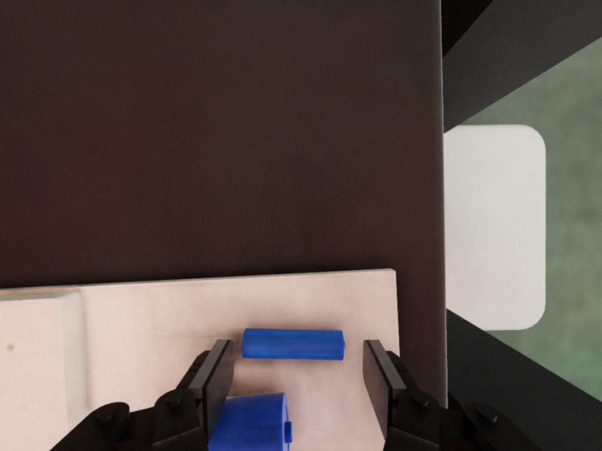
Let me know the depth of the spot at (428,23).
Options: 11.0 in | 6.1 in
6.1 in
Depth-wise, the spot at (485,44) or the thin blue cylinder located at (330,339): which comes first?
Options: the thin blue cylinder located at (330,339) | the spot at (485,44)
the thin blue cylinder located at (330,339)
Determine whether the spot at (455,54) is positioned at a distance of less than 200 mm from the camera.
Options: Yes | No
No
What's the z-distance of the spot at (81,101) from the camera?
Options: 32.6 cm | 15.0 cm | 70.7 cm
15.0 cm
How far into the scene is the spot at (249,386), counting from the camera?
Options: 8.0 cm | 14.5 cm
14.5 cm
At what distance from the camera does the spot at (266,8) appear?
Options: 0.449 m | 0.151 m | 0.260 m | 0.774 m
0.151 m
